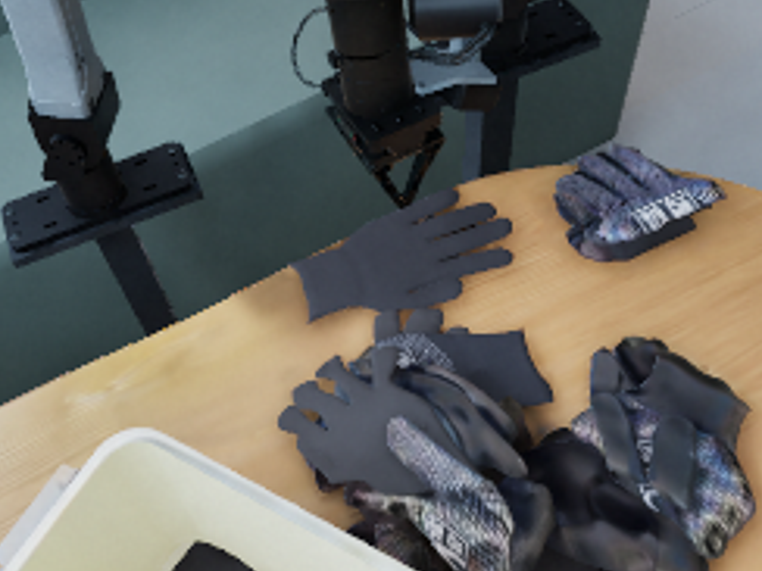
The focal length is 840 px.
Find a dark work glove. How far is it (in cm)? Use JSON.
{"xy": [407, 263], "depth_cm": 78.4}
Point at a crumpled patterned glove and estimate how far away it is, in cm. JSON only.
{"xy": [691, 460], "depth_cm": 61.7}
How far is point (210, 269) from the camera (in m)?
1.323
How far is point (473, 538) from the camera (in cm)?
58.1
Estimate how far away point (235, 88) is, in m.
1.214
